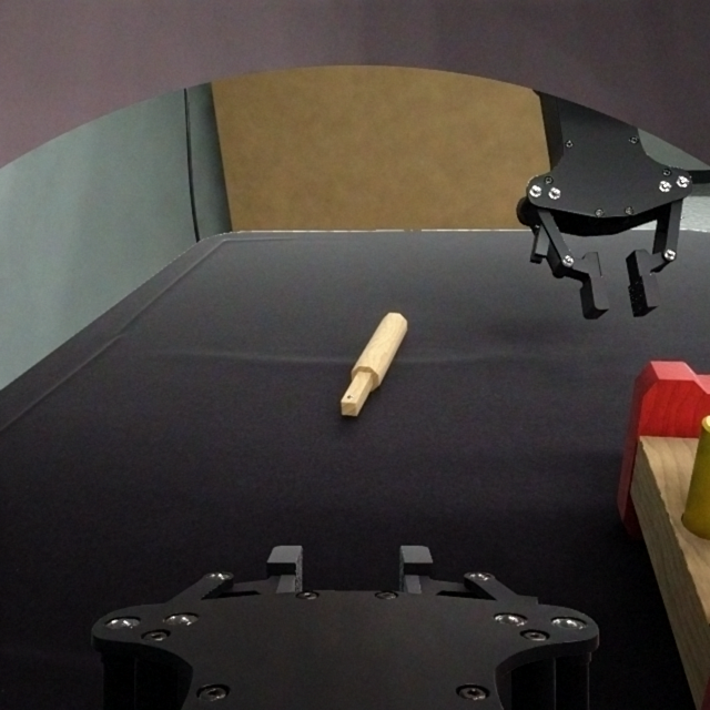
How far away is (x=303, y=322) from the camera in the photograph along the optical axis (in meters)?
0.549

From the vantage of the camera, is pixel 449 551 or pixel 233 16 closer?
pixel 233 16

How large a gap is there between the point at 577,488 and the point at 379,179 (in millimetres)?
1130

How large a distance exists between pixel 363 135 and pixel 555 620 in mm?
1320

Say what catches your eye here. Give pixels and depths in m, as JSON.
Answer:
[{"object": "handle", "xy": [364, 383], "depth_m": 0.417}]

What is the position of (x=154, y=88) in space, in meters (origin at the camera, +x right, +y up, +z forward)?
(-0.005, 0.007, 0.016)

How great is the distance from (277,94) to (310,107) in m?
0.071

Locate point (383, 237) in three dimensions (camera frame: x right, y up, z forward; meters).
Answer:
(0.033, 0.136, 0.758)

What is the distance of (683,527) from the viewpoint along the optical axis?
22.4cm

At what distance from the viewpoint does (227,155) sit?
1420 millimetres

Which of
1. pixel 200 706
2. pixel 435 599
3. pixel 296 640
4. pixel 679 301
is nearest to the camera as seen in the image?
pixel 200 706

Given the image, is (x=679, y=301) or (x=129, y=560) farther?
(x=679, y=301)

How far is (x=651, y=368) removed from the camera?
0.271 meters

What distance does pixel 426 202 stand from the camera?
54.15 inches

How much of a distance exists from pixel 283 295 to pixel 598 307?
1.089 ft

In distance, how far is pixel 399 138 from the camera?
4.358 feet

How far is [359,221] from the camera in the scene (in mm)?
1424

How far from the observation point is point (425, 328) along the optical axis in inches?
20.56
